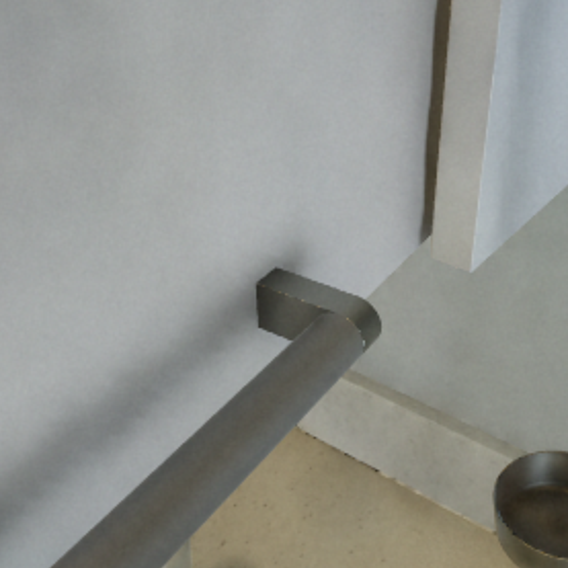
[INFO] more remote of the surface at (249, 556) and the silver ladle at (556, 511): The surface at (249, 556).
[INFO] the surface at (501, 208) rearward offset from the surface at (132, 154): 14.4 cm.
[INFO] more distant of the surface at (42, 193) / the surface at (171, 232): The surface at (171, 232).
